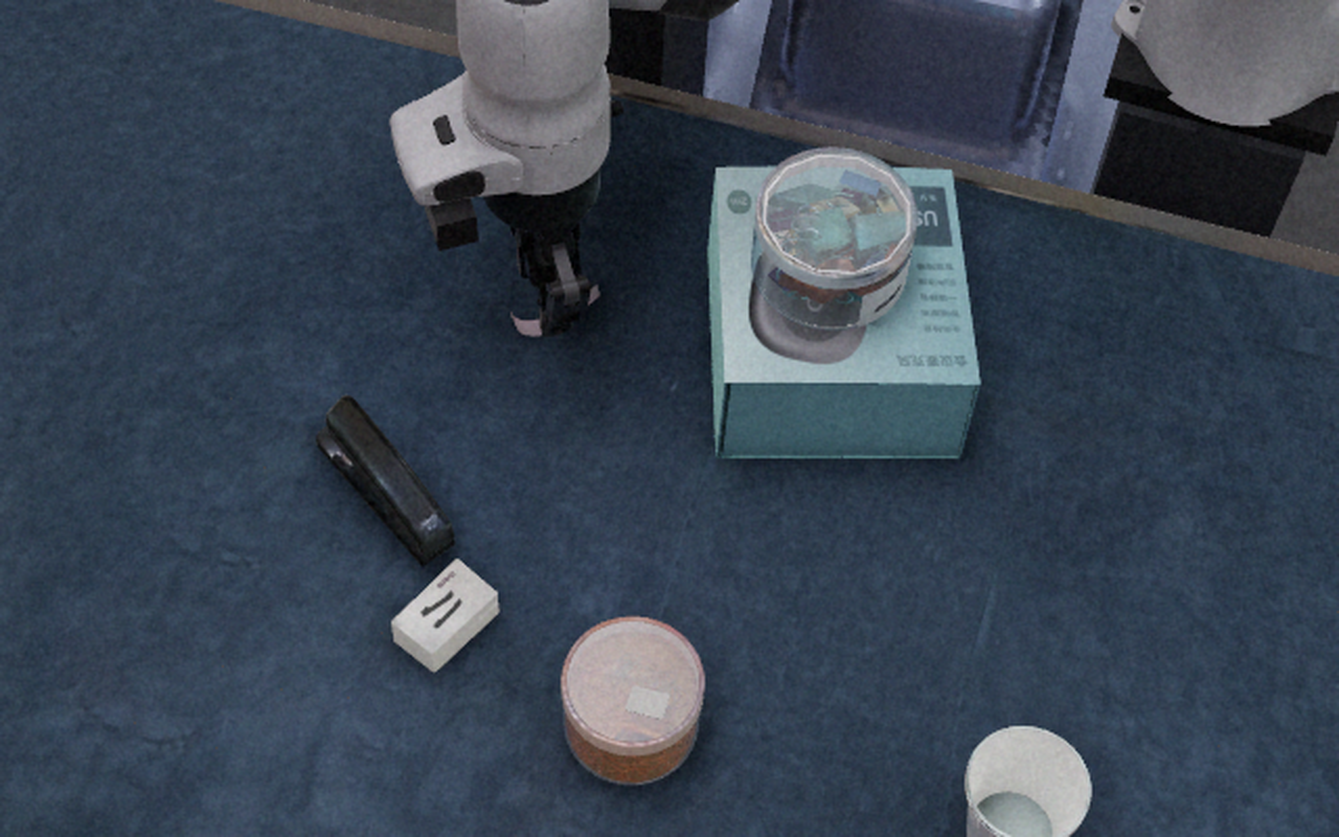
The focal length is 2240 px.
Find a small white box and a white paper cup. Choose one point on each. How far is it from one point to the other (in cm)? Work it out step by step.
Small white box: at (436, 622), depth ≈ 140.9 cm
White paper cup: at (1011, 764), depth ≈ 135.3 cm
Offset in the image plane ≈ 36.3 cm
Depth offset = 140.9 - 135.3 = 5.6 cm
Distance = √(offset in the image plane² + depth offset²) = √(36.3² + 5.6²) = 36.7 cm
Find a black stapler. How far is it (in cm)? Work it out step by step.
Pixel: (348, 453)
Opposite edges: (326, 412), (445, 550)
Apparent size = √((445 - 326)² + (550 - 412)²) = 182 px
Real size ≈ 11.9 cm
Depth = focal length · real size / apparent size = 2240 · 11.9 / 182 = 146.5 cm
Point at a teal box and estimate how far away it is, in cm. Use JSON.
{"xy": [915, 369], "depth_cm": 144.4}
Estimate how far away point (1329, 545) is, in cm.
149.3
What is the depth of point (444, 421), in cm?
152.0
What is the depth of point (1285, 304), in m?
1.596
